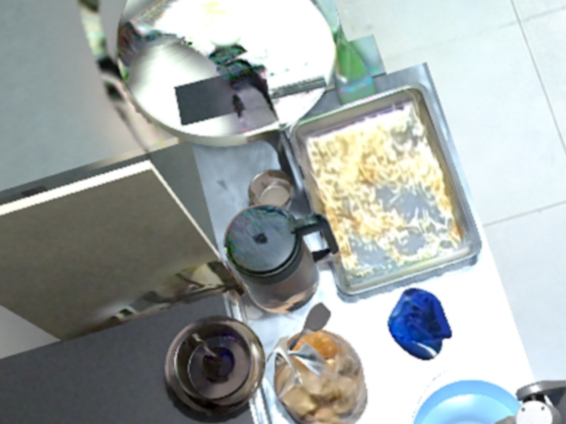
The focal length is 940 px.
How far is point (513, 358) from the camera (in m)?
1.83
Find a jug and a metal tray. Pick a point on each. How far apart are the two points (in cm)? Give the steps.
Jug: pixel (257, 231), depth ≈ 169.1 cm
Metal tray: pixel (374, 163), depth ≈ 195.2 cm
Difference across the image ≈ 27.7 cm
Depth difference = 195.2 - 169.1 = 26.1 cm
Total distance = sqrt(difference across the image^2 + depth difference^2) = sqrt(27.7^2 + 26.1^2) = 38.1 cm
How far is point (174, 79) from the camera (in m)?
2.00
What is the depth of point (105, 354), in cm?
187.7
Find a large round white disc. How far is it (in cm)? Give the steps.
Pixel: (158, 18)
Opposite edges: (115, 50), (337, 50)
Size in the image = 337 - 115 = 222 px
Real size ≈ 48.3 cm
Depth = focal length * real size / size in the image = 940 * 48.3 / 222 = 204.5 cm
